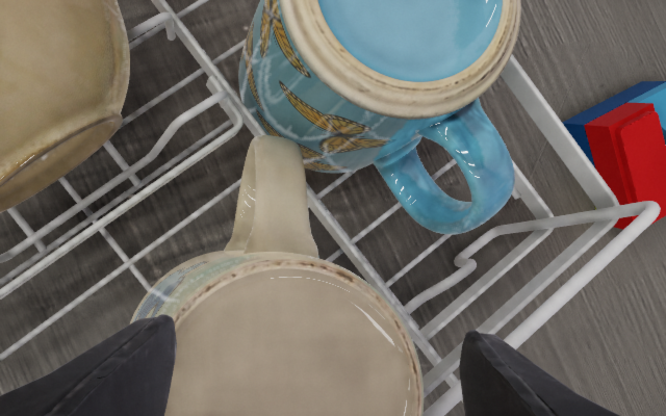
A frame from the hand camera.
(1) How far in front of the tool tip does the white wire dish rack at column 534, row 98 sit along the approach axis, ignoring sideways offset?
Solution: The white wire dish rack at column 534, row 98 lies ahead of the gripper tips, along the gripper axis, by 160 millimeters.
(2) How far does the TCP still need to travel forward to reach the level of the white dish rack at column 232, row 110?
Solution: The fingertips would come level with the white dish rack at column 232, row 110 after a forward move of 156 millimeters.
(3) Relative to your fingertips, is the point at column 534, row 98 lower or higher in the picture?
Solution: The point at column 534, row 98 is higher in the picture.
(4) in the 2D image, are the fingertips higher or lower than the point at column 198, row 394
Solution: In the 2D image, the fingertips appear higher than the point at column 198, row 394.
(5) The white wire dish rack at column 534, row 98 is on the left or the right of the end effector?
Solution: For alignment with the white wire dish rack at column 534, row 98, the direction of travel is right.
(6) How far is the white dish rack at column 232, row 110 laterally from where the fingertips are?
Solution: The TCP must translate sideways to align with the white dish rack at column 232, row 110, by 41 millimeters left.
